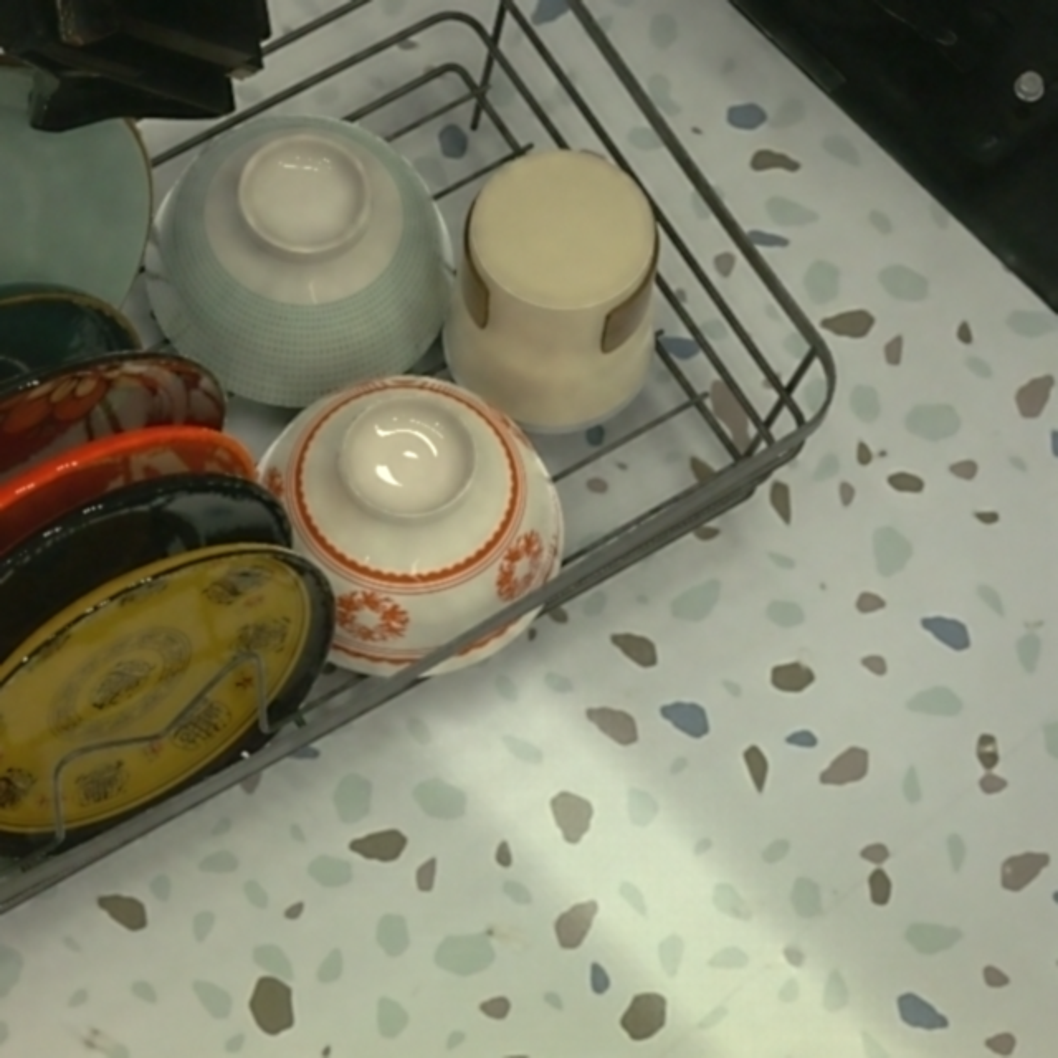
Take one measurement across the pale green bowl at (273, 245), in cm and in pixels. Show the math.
Physical span ≈ 10.9 cm
Opposite edges: (153, 308), (437, 210)
Apparent span = √((437 − 153)² + (308 − 210)²) = 300 px
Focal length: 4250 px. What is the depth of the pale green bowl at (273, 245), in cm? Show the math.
Depth = focal length × physical span / apparent span = 4250 × 10.9 / 300 = 154.4 cm
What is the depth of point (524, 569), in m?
1.49
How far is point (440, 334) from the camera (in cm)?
158.6
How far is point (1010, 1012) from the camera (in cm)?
149.1
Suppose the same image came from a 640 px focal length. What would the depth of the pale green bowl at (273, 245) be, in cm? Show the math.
Depth = focal length × physical span / apparent span = 640 × 10.9 / 300 = 23.3 cm
